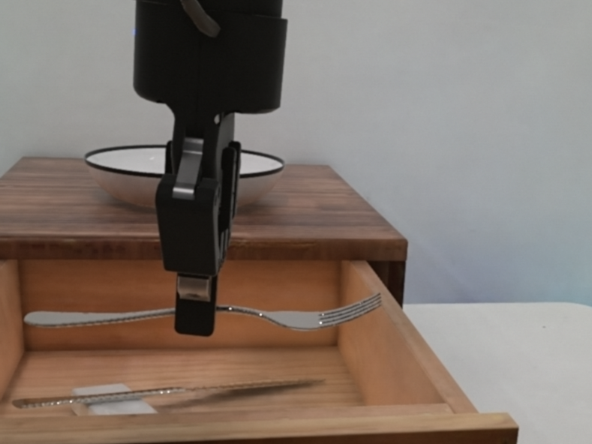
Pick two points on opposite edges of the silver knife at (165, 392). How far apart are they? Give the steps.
Actual size: about 22.4 cm
Opposite edges: (12, 404), (325, 380)
Apparent size = sqrt((325 - 12)^2 + (404 - 380)^2) = 314 px
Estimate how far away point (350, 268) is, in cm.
68.3
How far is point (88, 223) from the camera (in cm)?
67.4
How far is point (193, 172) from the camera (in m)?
0.410
